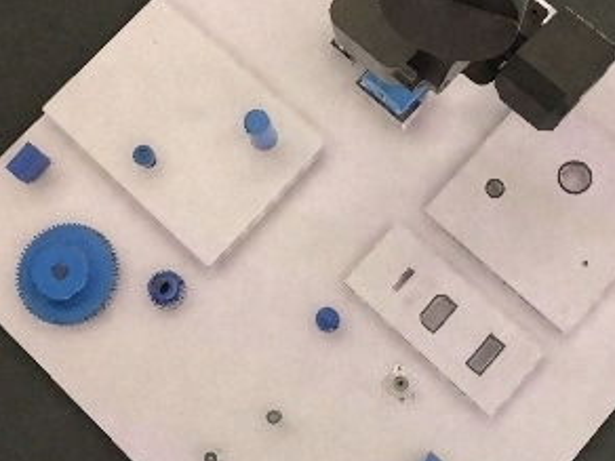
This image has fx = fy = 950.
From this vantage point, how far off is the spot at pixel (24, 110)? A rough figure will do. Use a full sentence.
The distance from the camera to the spot at pixel (24, 110) comes out to 0.63 m.
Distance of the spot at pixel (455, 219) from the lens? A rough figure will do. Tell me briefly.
The depth of the spot at pixel (455, 219) is 0.58 m.
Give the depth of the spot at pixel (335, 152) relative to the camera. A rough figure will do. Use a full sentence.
From where the picture was taken, the spot at pixel (335, 152) is about 0.60 m away.
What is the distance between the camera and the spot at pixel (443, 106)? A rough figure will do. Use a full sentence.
By my estimate, the spot at pixel (443, 106) is 0.60 m from the camera.
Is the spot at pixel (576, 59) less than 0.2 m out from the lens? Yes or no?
no
